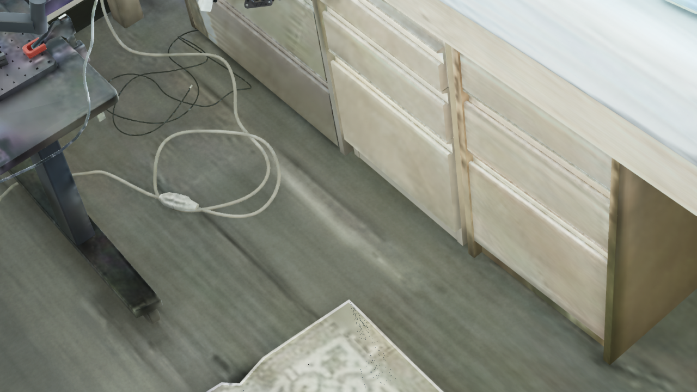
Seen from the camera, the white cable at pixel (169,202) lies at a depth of 3.25 m.
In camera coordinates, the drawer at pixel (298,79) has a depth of 3.28 m.
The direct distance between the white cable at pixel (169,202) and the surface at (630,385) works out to 1.15 m.
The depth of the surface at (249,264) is 3.14 m.
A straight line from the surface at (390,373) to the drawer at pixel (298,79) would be 0.78 m long.
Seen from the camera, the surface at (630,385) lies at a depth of 2.83 m.
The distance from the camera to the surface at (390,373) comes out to 2.90 m.
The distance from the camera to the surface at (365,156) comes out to 3.22 m.
